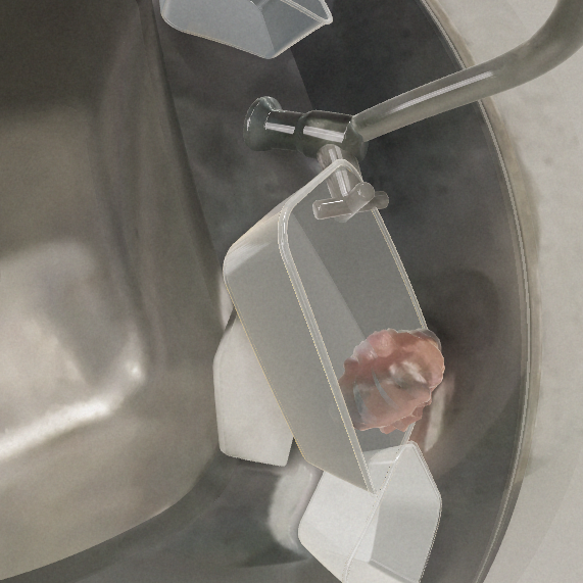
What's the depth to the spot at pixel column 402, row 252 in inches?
approx. 7.0 inches
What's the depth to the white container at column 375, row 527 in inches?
approx. 8.2 inches
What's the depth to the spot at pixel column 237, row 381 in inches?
approx. 5.0 inches
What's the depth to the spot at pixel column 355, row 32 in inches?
approx. 5.6 inches
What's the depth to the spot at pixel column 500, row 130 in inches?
approx. 4.9 inches
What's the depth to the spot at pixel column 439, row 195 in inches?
approx. 5.8 inches
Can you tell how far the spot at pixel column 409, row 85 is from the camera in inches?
approx. 5.3 inches
